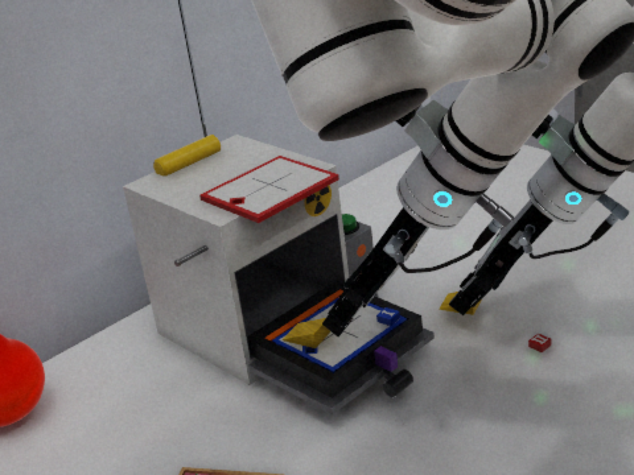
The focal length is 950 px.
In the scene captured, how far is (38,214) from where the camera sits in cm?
96.6

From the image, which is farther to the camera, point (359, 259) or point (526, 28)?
point (359, 259)

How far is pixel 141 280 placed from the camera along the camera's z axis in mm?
1077

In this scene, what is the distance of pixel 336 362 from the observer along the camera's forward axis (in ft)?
2.770

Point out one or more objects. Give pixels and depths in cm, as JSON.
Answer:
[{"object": "cabinet", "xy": [239, 273], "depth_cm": 103.7}, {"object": "blue-framed rectangular panel", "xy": [329, 351], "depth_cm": 86.0}, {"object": "red-bordered white panel", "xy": [256, 193], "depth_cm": 85.9}]

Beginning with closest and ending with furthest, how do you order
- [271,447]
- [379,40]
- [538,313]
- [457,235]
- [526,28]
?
[379,40], [526,28], [271,447], [538,313], [457,235]

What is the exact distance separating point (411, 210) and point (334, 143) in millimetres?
538

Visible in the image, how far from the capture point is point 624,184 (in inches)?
46.23

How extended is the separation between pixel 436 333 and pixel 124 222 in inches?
14.07

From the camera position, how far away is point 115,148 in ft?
3.301

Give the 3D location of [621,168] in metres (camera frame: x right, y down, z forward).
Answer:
(0.255, -0.058, 0.789)

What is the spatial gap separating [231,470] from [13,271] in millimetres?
323

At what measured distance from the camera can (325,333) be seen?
2.880 ft

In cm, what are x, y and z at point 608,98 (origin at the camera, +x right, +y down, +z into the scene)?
(23.6, -11.3, 76.6)

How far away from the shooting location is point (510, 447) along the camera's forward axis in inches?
31.03

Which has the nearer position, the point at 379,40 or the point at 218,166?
the point at 379,40

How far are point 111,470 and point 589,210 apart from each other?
0.628 m

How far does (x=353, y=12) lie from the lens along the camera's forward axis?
1.406 feet
